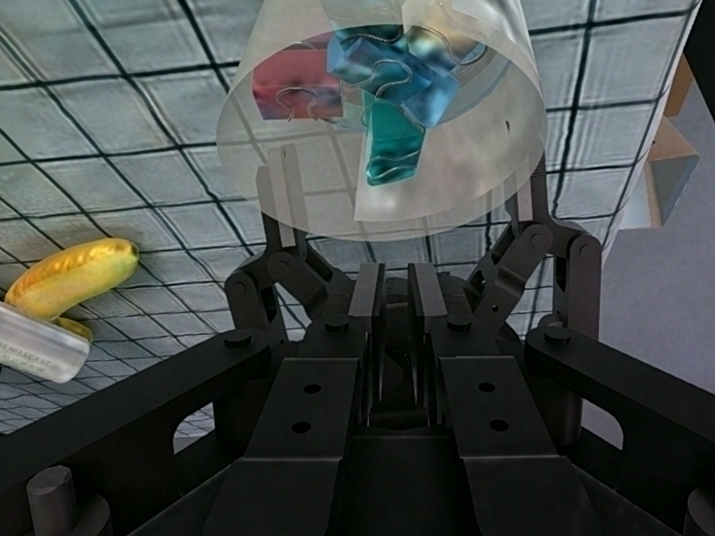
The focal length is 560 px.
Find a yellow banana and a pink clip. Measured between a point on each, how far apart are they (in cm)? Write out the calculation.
Yellow banana: at (94, 270), depth ≈ 32.8 cm
Pink clip: at (300, 92), depth ≈ 17.9 cm
Gap in the image plane ≈ 16.5 cm
Depth gap = 32.8 - 17.9 = 14.9 cm
Straight-line distance = √(gap in the image plane² + depth gap²) = √(16.5² + 14.9²) = 22.2 cm
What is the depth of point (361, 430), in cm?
8.3
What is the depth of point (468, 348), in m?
0.103
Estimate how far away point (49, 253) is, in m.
0.361
